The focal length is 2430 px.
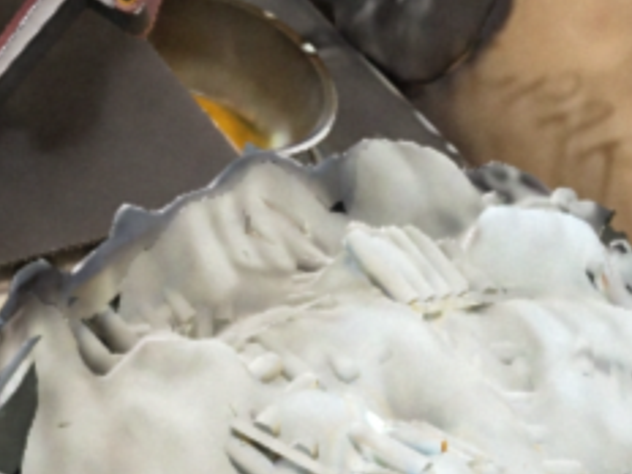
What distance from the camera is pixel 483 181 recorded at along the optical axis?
83.8 centimetres

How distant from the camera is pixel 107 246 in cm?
71.5

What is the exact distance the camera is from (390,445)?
0.67 m

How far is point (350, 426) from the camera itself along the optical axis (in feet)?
2.23

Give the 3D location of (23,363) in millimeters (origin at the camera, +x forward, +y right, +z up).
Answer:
(681, -82, -36)

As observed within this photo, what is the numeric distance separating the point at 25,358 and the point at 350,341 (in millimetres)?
97

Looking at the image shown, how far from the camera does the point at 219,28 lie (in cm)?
100.5

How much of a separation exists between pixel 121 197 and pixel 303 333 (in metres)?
0.13

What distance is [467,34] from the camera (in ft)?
3.52

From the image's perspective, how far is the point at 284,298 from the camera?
74.5cm

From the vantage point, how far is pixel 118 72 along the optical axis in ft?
2.82

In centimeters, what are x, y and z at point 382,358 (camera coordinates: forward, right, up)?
(71.2, 1.9, -3.5)

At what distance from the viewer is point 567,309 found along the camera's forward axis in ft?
2.54

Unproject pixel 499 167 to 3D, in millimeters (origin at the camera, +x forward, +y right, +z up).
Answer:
(842, 63, 24)
